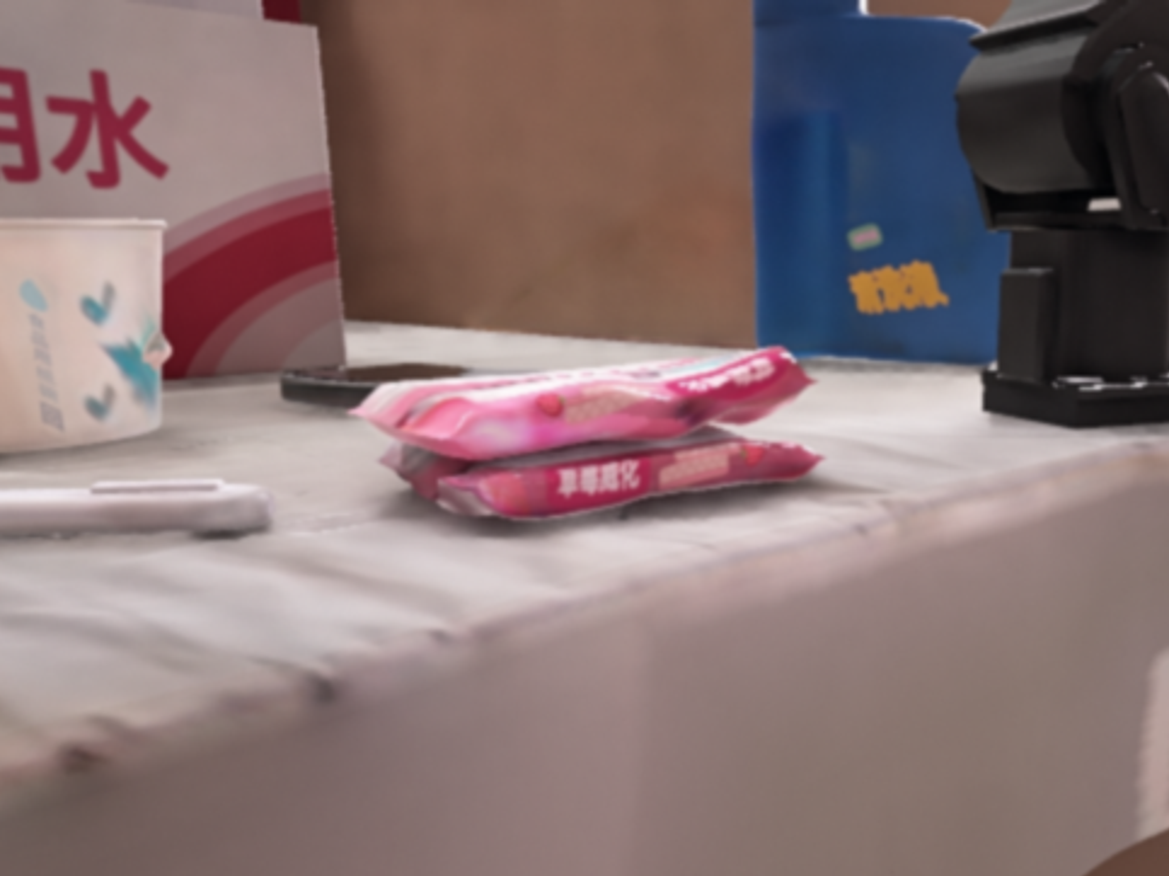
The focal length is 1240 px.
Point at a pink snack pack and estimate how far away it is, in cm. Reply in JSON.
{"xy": [647, 395], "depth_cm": 32.5}
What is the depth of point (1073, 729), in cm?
41.2
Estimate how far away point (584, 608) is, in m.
0.243
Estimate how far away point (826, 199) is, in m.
0.686
